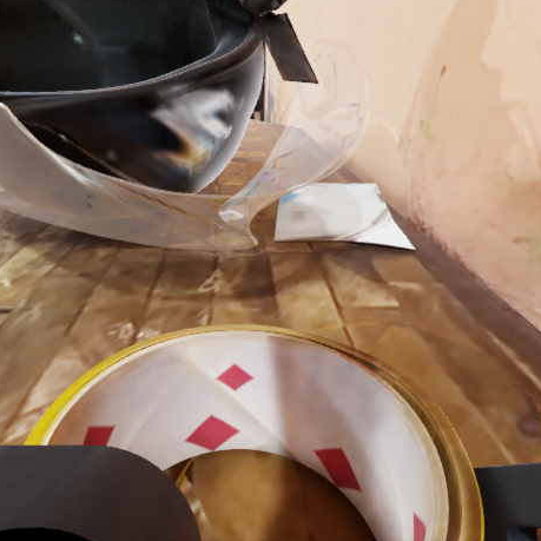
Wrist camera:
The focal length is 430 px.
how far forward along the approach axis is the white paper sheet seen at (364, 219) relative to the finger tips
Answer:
~253 mm.
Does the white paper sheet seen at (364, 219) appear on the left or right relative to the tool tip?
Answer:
Right.
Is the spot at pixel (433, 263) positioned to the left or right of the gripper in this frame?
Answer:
Right.
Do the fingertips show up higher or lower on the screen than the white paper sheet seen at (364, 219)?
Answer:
Lower.
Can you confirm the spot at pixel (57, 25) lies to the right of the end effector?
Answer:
No.
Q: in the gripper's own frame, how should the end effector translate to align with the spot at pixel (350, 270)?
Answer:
70 mm to the right / 70 mm up.
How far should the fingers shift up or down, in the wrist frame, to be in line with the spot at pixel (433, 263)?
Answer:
76 mm up.
